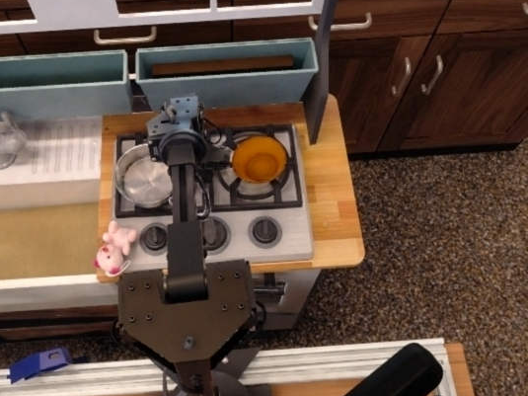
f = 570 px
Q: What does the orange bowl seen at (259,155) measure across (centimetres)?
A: Around 8.0 cm across.
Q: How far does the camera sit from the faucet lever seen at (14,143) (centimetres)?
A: It's about 85.5 cm away.
